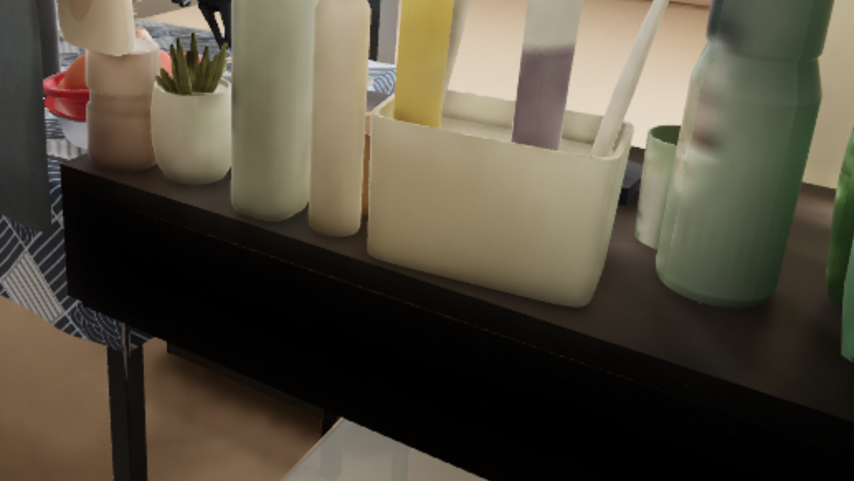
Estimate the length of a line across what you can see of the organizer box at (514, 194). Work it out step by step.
Real size ≈ 15.6 cm
Edges: (370, 163), (614, 217)
Size in the image = √((614 − 370)² + (217 − 163)²) = 250 px
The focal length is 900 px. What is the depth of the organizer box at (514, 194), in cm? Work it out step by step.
Depth = focal length × real size / size in the image = 900 × 15.6 / 250 = 56.2 cm
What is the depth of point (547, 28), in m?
0.558
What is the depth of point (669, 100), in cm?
222.4
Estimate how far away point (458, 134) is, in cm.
56.6
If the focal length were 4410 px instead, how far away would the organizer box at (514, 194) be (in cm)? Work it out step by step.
Depth = focal length × real size / size in the image = 4410 × 15.6 / 250 = 275.2 cm
